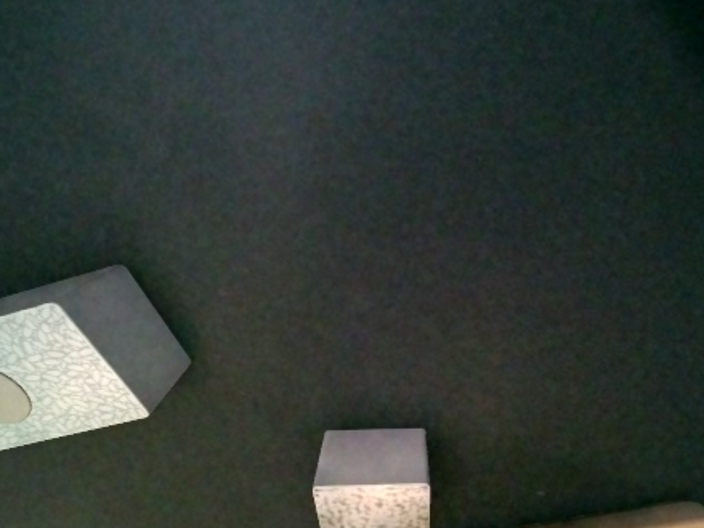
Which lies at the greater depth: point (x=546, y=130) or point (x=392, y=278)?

It would be point (x=392, y=278).

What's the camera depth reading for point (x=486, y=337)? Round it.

That's 10 cm.

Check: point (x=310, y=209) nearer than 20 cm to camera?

yes

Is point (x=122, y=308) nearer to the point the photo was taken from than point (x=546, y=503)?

yes

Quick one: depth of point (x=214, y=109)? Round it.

Looks like 8 cm.

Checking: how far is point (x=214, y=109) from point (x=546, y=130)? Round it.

The distance is about 8 cm.

